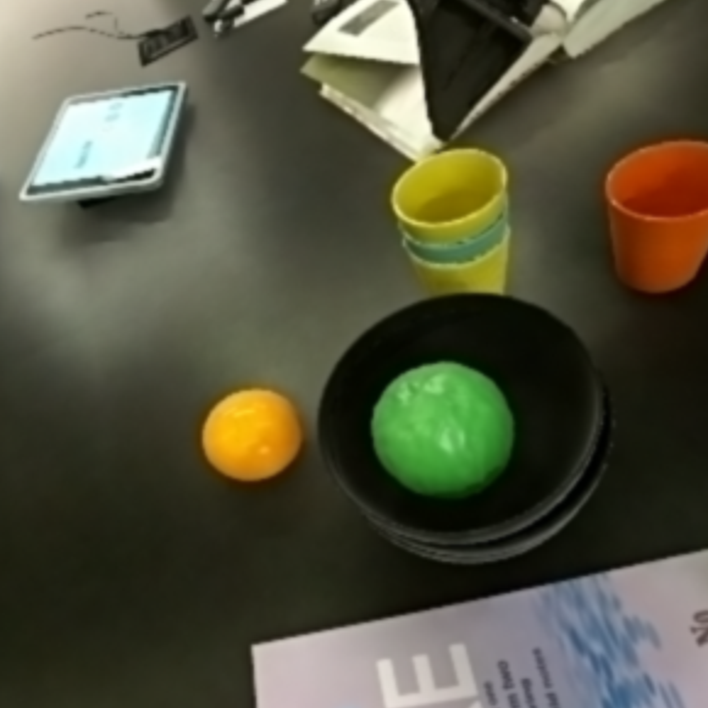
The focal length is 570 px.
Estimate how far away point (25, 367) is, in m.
0.656
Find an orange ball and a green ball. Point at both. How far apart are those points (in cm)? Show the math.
Orange ball: pixel (252, 426), depth ≈ 41.7 cm
Green ball: pixel (452, 445), depth ≈ 30.1 cm
Gap in the image plane ≈ 12.0 cm
Depth gap = 41.7 - 30.1 = 11.6 cm
Straight-line distance = sqrt(gap in the image plane^2 + depth gap^2) = sqrt(12.0^2 + 11.6^2) = 16.7 cm
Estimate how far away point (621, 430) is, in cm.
38.2
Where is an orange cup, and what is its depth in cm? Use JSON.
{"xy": [650, 230], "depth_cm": 37.4}
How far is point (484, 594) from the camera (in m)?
0.356
